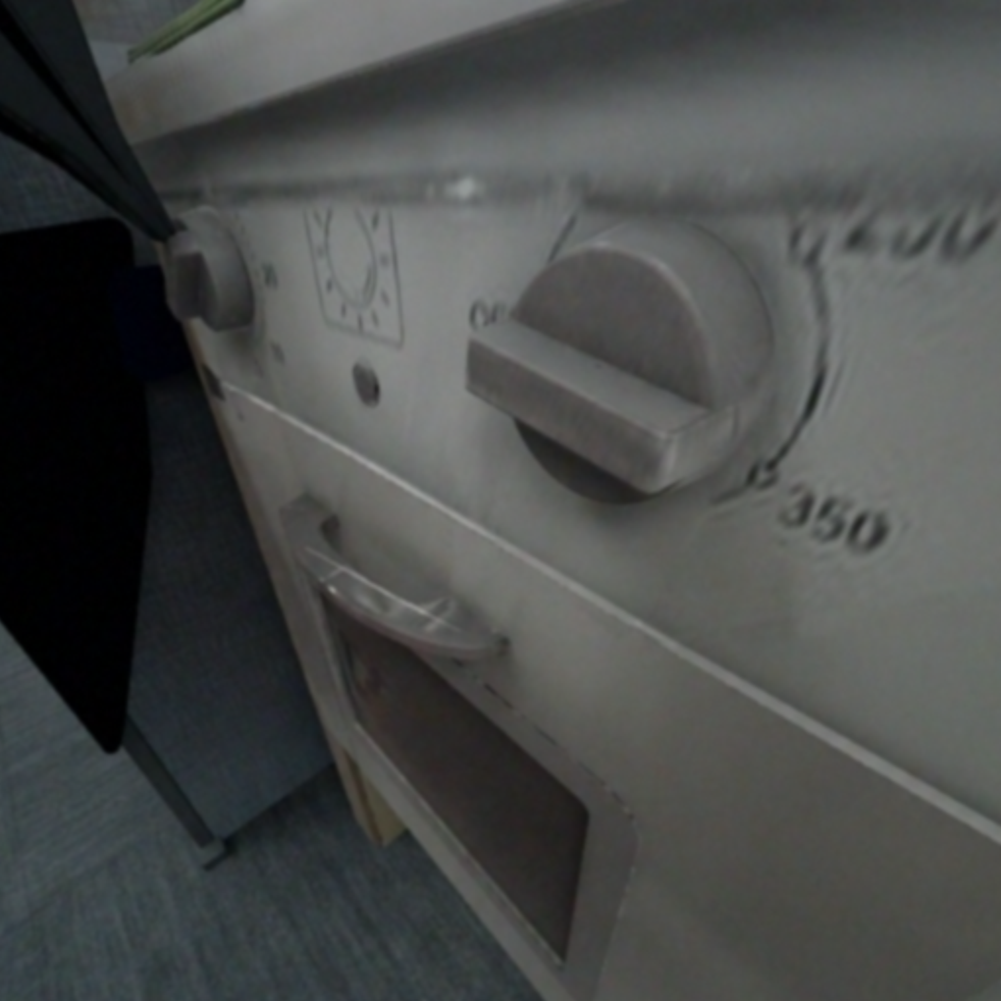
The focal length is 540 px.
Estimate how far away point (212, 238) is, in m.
0.19
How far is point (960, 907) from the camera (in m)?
0.09
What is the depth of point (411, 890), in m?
0.56
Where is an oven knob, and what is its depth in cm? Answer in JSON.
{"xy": [589, 354], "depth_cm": 8.3}
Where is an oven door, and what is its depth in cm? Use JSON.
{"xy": [691, 970], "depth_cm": 16.3}
